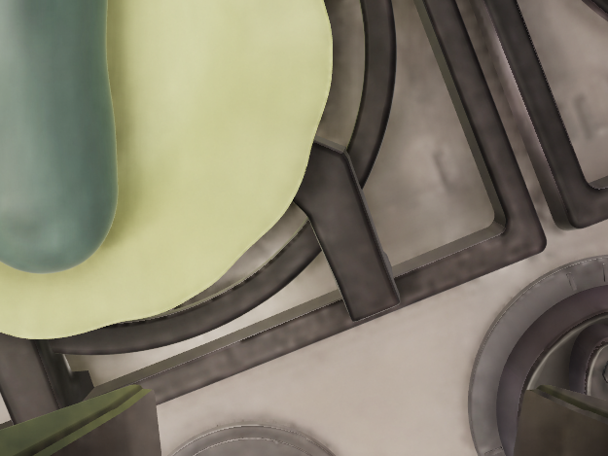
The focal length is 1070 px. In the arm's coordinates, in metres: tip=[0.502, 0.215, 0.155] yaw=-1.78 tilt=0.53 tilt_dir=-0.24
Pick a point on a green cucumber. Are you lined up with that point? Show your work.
Green cucumber: at (37, 213)
Spot straight below the gripper: (309, 252)
Error right in the picture ≈ -0.043 m
Error up in the picture ≈ 0.015 m
Picture right, in the arm's axes = (cos(yaw), sin(yaw)) = (cos(-1.78), sin(-1.78)) = (-0.208, -0.978)
Picture up, in the arm's axes = (-sin(yaw), cos(yaw)) = (0.978, -0.208)
Move = error right × picture right + error up × picture up = -0.043 × (-0.208, -0.978) + 0.015 × (0.978, -0.208) = (0.024, 0.039) m
Goal = tip + move = (0.502, 0.215) + (0.024, 0.039) = (0.526, 0.254) m
Distance to move = √(0.024² + 0.039²) = 0.046 m
Lined up (within 0.02 m)? 0.046 ≥ 0.02, so no
